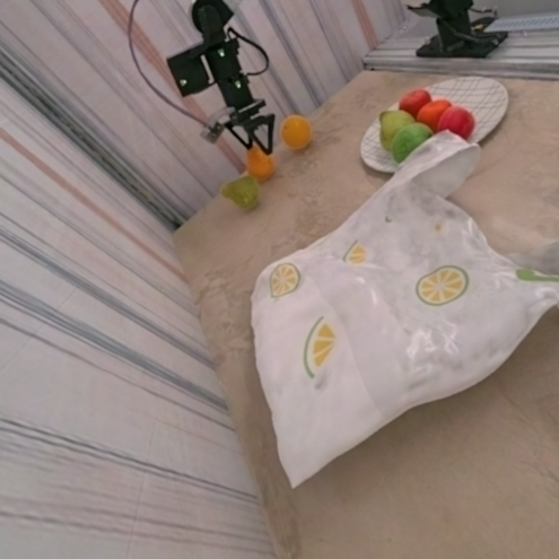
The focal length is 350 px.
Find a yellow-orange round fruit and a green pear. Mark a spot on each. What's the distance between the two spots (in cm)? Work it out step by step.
Yellow-orange round fruit: pixel (299, 127), depth ≈ 81.8 cm
Green pear: pixel (235, 190), depth ≈ 77.4 cm
Offset across the image ≈ 21.3 cm
Depth offset = 81.8 - 77.4 = 4.4 cm
Total distance = √(offset across the image² + depth offset²) = √(21.3² + 4.4²) = 21.7 cm
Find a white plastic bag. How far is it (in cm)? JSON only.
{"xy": [410, 262], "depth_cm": 44.0}
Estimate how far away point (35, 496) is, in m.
0.209
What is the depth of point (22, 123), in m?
0.634
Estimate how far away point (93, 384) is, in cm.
31.4
